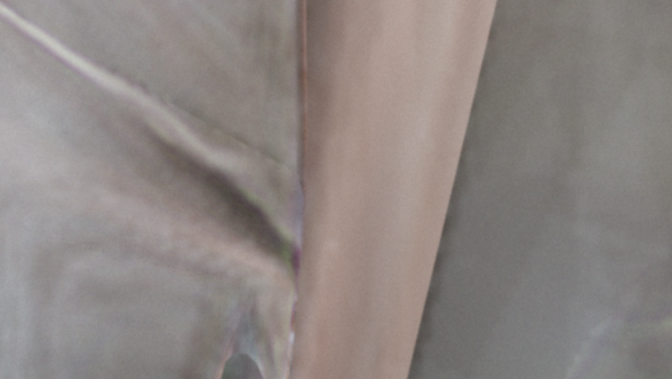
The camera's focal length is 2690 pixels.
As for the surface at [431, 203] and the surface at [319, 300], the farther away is the surface at [431, 203].
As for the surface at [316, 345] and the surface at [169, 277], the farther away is the surface at [316, 345].
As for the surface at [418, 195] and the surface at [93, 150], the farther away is the surface at [418, 195].
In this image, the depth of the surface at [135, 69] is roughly 52 centimetres.
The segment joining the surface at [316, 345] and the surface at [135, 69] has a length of 34 centimetres.
